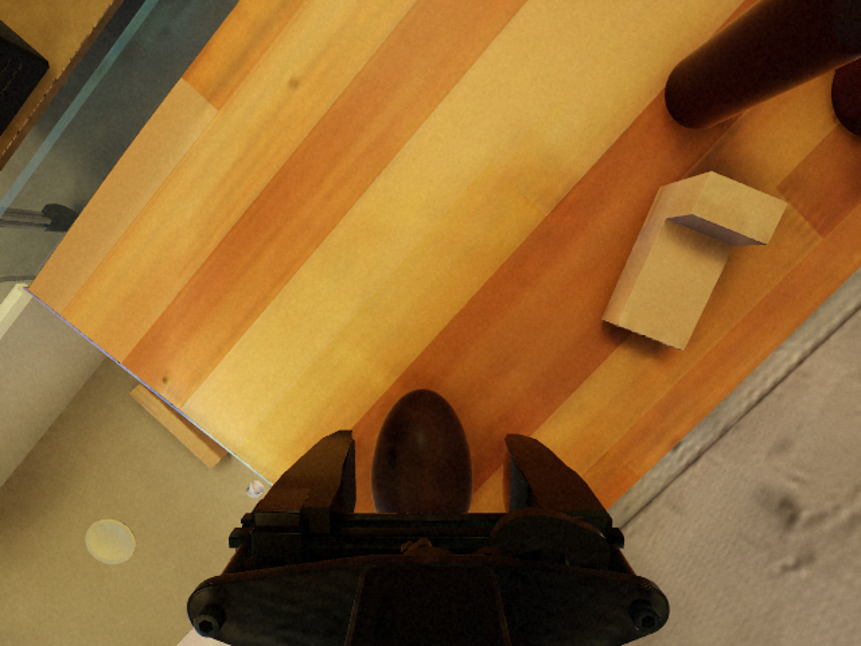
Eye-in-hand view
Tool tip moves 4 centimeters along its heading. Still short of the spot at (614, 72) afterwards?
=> No
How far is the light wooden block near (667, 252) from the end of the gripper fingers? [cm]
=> About 11.7 centimeters
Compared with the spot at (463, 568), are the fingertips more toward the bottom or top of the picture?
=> Top
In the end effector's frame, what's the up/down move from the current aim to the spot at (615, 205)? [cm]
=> 9.6 centimeters up
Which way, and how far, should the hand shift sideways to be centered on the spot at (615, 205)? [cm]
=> 7.4 centimeters right
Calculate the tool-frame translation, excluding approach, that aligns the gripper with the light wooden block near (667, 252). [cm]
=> 8.7 centimeters right; 7.7 centimeters up
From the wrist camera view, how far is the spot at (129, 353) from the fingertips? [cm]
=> About 13.3 centimeters
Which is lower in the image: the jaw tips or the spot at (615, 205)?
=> The jaw tips
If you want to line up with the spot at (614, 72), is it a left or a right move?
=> Right
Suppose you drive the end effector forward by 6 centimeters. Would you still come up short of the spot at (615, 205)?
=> No
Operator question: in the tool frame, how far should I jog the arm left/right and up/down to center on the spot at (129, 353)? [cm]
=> 12.5 centimeters left; 3.6 centimeters up
